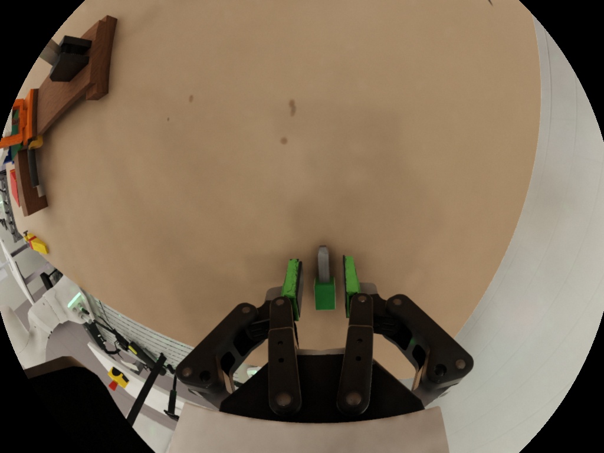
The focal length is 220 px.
- please estimate depth for point [284, 47]
- 11.0 cm.
- Camera distance of the peg at [324, 285]?
- 15.7 cm.
- Kindly provide the distance between point [204, 248] and the emergency stop button at [121, 380].
- 102.4 cm.
- Estimate the distance that separates the peg at [324, 285] and point [284, 47].
- 17.3 cm.
